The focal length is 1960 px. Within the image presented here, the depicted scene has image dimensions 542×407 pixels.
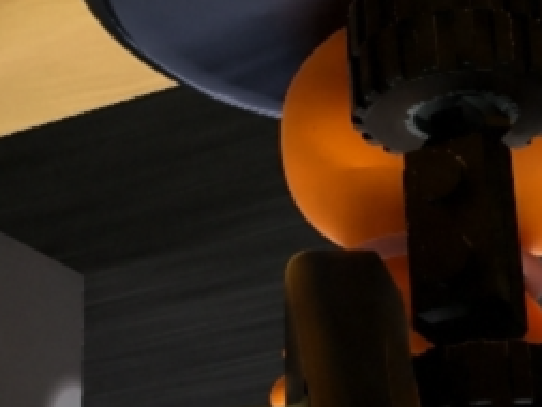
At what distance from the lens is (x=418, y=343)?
7.93 inches

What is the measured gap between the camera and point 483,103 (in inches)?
7.08

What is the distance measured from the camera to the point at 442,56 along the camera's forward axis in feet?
0.582

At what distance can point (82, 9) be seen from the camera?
0.451 metres

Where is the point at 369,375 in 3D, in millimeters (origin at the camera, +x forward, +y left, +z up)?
(142, -7, -12)

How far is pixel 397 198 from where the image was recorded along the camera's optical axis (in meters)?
0.209

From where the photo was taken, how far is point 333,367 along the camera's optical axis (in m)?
0.143

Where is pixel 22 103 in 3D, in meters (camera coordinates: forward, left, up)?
(0.495, 0.063, 0.025)

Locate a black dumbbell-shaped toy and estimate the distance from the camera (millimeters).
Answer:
(438, 88), 180 millimeters

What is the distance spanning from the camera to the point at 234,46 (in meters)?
0.227

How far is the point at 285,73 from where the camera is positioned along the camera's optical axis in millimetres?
234
